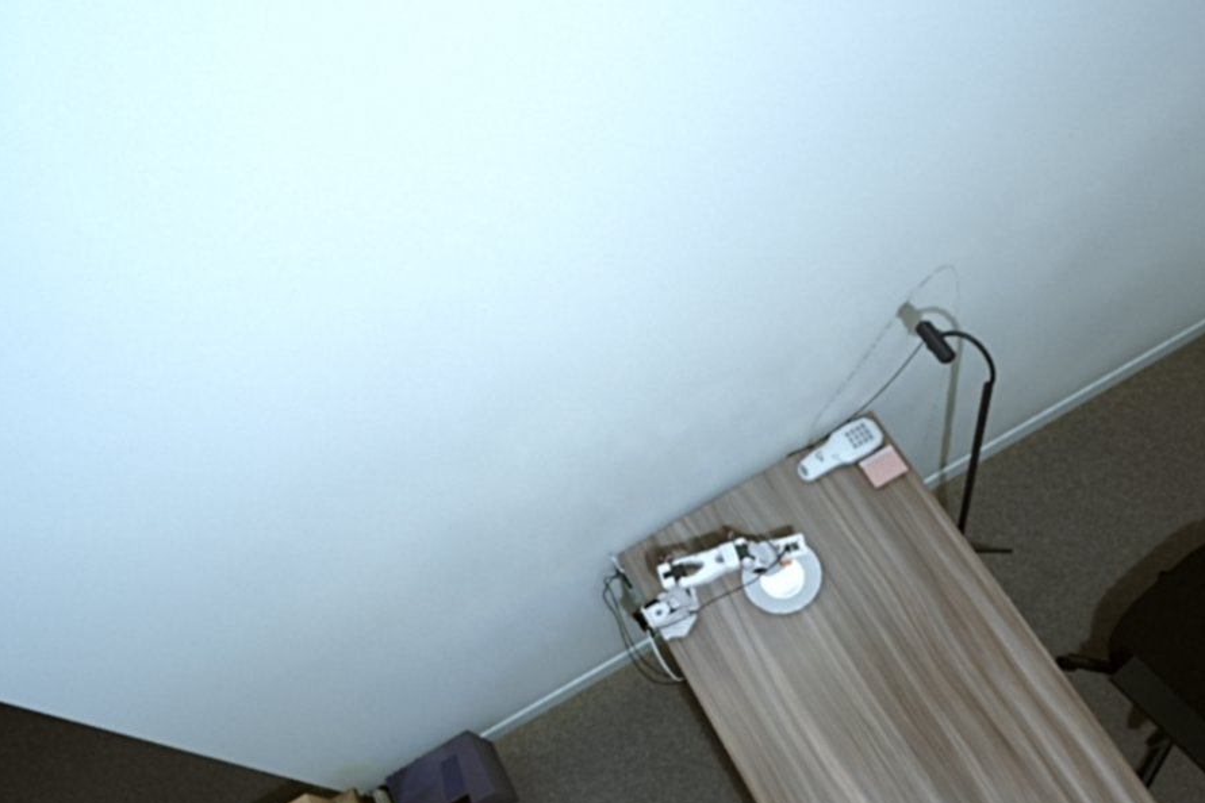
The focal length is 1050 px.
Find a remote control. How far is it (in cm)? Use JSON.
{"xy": [862, 440], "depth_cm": 239.5}
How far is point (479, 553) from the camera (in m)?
2.136
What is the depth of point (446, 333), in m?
1.540
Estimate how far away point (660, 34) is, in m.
1.279
